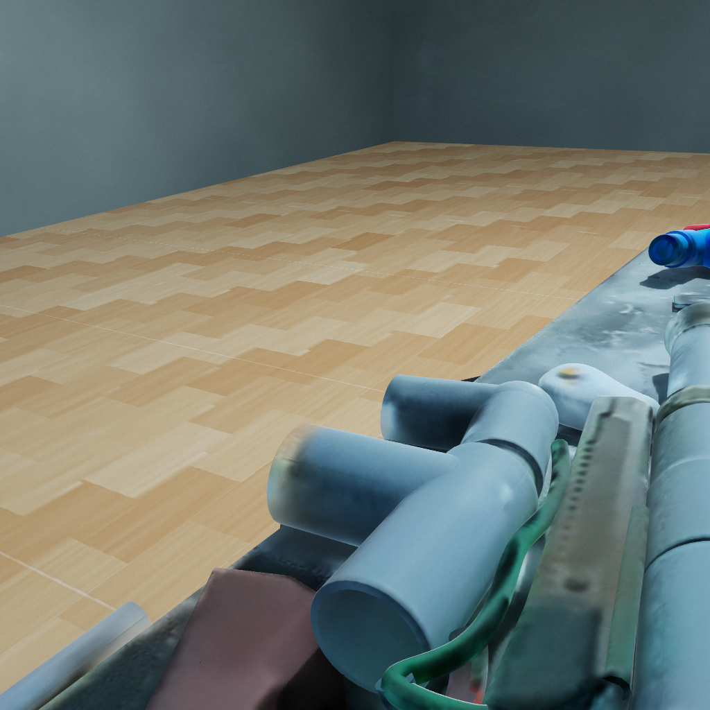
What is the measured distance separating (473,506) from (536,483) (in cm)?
3.7

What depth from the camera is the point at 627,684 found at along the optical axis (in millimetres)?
137

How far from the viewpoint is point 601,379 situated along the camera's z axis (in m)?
0.272

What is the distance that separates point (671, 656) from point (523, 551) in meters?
0.044

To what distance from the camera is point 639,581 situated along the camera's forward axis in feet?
0.534

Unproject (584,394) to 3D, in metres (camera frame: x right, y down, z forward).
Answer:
(0.079, 0.014, 0.262)

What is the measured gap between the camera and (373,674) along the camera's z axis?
6.59 inches

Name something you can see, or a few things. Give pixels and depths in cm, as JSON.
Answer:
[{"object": "blue plastic water tap", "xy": [690, 251], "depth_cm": 41.3}]

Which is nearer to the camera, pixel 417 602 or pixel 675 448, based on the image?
pixel 417 602

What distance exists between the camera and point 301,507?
20.4 cm

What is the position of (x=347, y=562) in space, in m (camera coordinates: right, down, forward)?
(-0.002, 0.045, 0.166)

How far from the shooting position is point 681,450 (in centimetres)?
19.9

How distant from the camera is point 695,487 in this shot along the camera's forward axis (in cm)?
17.9

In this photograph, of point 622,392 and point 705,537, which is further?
point 622,392

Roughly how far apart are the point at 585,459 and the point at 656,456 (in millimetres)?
19

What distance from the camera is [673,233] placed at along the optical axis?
41.8 cm

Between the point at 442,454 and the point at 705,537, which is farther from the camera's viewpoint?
the point at 442,454

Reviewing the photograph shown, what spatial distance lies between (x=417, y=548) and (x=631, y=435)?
89mm
